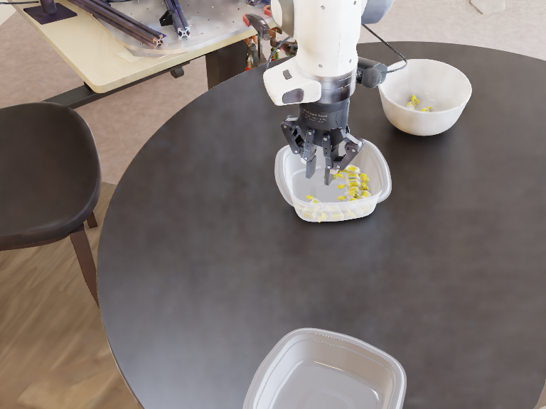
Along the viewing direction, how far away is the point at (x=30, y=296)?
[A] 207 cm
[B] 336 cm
[A]
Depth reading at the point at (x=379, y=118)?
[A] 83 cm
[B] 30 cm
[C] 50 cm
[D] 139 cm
[D]
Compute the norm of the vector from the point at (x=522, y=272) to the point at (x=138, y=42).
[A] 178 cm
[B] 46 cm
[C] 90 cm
[C]
